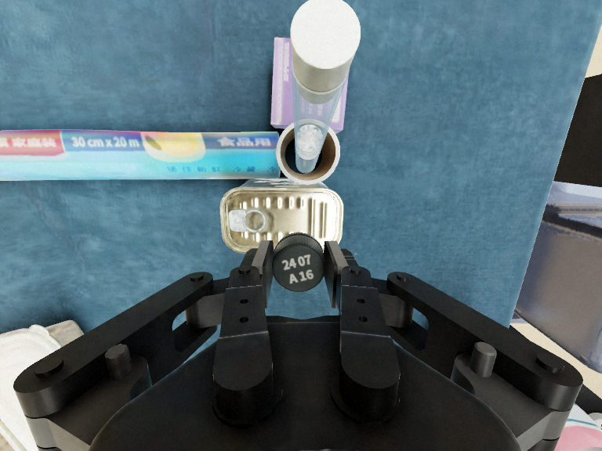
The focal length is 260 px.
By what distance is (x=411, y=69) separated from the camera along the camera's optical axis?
260 mm

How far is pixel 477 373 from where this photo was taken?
0.070 m

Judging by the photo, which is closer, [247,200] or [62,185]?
[247,200]

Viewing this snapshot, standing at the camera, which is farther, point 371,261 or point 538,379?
point 371,261

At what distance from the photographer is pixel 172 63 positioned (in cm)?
25.2

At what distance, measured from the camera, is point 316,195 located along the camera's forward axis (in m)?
0.205

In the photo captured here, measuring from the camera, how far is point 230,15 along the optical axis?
0.795ft

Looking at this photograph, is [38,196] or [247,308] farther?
[38,196]

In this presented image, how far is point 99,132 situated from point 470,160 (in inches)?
14.85

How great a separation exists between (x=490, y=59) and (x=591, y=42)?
0.330 feet

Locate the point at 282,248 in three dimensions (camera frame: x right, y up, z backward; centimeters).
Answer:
(-1.0, -1.3, -14.1)

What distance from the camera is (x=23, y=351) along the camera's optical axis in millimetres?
274

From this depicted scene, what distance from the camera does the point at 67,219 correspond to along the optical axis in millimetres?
293

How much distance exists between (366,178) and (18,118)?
0.362 m

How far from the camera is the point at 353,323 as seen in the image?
7.1 centimetres

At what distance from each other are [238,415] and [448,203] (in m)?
0.318

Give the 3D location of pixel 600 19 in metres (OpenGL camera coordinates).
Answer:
(0.291, 0.201, -0.253)
